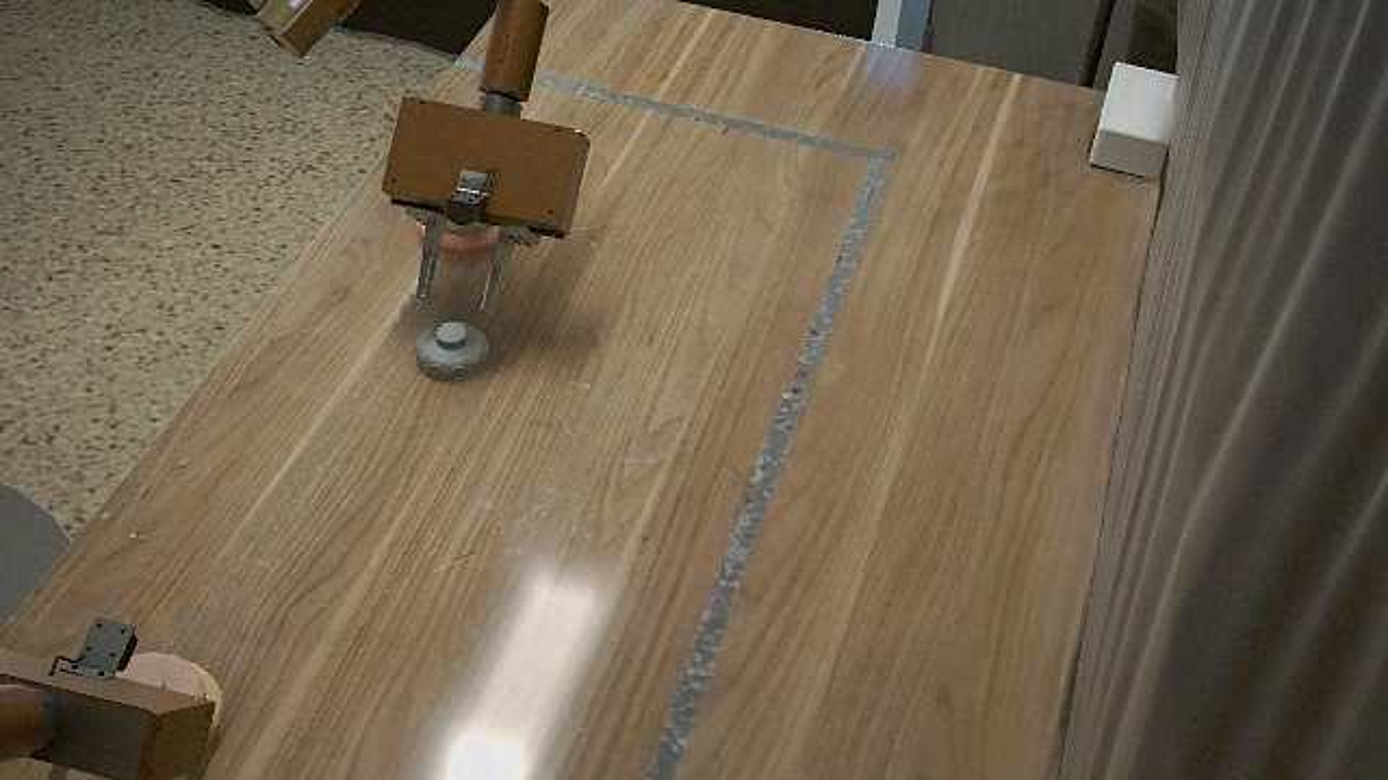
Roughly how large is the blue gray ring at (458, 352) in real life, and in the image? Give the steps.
Physical span ≈ 6.1 cm
Opposite edges: (414, 349), (487, 349)
Apparent span = 487 − 414 = 73 px
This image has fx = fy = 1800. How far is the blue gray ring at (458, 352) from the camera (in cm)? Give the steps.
Distance = focal length × physical span ÷ apparent span = 1800 × 6.1 ÷ 73 = 150.4 cm
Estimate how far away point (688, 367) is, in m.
1.544
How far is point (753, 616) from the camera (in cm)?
133.4
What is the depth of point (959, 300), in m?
1.640
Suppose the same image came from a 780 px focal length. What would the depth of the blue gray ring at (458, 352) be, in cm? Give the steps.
Distance = focal length × physical span ÷ apparent span = 780 × 6.1 ÷ 73 = 65.2 cm
